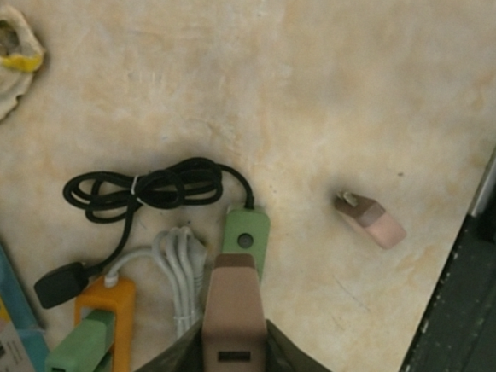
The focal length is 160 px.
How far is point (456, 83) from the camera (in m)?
0.173
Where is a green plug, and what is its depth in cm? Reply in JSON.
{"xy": [74, 369], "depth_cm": 13.6}
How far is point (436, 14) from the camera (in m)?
0.167
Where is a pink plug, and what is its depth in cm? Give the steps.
Location: (241, 343)
Edges: (202, 327), (266, 327)
Apparent size = 266 - 202 = 64 px
Actual size ≈ 2.5 cm
Distance = focal length × actual size / apparent size = 160 × 2.5 / 64 = 6.2 cm
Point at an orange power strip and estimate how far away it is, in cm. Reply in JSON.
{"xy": [107, 297], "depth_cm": 18.0}
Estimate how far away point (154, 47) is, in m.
0.181
